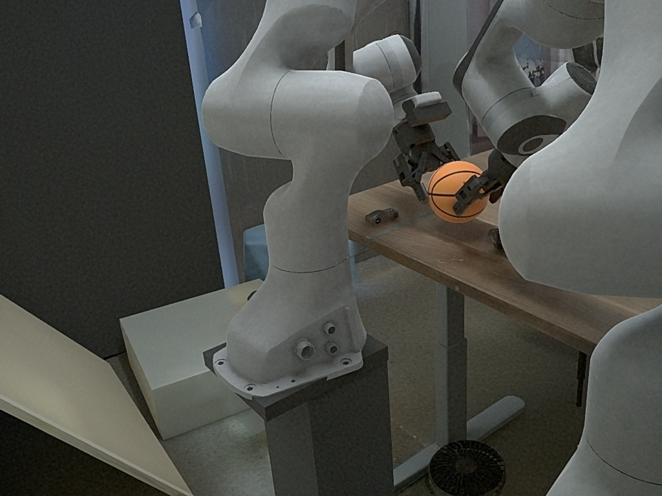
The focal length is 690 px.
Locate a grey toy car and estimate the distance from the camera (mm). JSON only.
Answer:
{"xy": [388, 213], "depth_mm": 1429}

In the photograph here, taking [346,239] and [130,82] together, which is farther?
[130,82]

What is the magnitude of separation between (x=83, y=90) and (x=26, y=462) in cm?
119.9

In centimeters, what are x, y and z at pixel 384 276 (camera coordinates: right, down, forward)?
(23.8, 12.9, 308.7)

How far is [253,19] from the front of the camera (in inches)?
103.22

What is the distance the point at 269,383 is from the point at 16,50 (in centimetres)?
170.9

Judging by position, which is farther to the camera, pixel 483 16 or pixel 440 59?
pixel 440 59

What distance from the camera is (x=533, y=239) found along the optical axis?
1.556 feet

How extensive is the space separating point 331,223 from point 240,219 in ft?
6.602

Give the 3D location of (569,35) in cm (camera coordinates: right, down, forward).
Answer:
(28.1, -25.0, 81.2)

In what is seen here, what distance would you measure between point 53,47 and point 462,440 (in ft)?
5.718

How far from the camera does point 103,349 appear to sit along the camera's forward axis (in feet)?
8.574

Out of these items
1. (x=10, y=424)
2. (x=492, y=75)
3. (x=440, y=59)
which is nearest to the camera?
(x=492, y=75)

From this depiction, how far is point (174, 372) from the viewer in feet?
7.133

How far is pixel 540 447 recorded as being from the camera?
2.026 m

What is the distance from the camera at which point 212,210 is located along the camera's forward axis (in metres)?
2.696

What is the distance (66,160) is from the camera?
2.309m

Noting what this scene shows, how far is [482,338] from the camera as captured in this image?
2.575 meters

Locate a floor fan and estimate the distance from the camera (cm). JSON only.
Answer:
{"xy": [460, 478], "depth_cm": 185.6}
